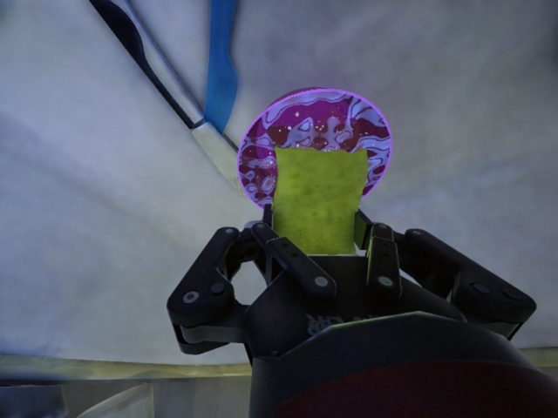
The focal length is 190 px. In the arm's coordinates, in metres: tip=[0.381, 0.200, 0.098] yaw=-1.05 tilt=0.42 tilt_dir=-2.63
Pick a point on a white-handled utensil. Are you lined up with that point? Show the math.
White-handled utensil: pixel (143, 52)
Spot straight below the gripper: (306, 199)
Gap right in the image ≈ -0.120 m
Gap up in the image ≈ 0.101 m
Image right, in the arm's axes = (cos(yaw), sin(yaw)) = (cos(-1.05), sin(-1.05)) = (0.498, -0.867)
Image up, in the arm's axes = (-sin(yaw), cos(yaw)) = (0.867, 0.498)
Move = gap right · image right + gap up · image up = -0.120 · (0.498, -0.867) + 0.101 · (0.867, 0.498) = (0.028, 0.154) m
Goal = tip + move = (0.381, 0.200) + (0.028, 0.154) = (0.409, 0.354) m
Length of the move = √(0.028² + 0.154²) = 0.157 m
Lined up (within 0.02 m)? 0.157 ≥ 0.02, so no
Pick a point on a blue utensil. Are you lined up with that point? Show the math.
Blue utensil: pixel (218, 45)
Spot straight below the gripper: (306, 199)
Gap right in the image ≈ -0.070 m
Gap up in the image ≈ 0.106 m
Image right, in the arm's axes = (cos(yaw), sin(yaw)) = (cos(-1.05), sin(-1.05)) = (0.498, -0.867)
Image up, in the arm's axes = (-sin(yaw), cos(yaw)) = (0.867, 0.498)
Move = gap right · image right + gap up · image up = -0.070 · (0.498, -0.867) + 0.106 · (0.867, 0.498) = (0.057, 0.113) m
Goal = tip + move = (0.381, 0.200) + (0.057, 0.113) = (0.438, 0.313) m
Length of the move = √(0.057² + 0.113²) = 0.127 m
Lined up (within 0.02 m)? 0.127 ≥ 0.02, so no
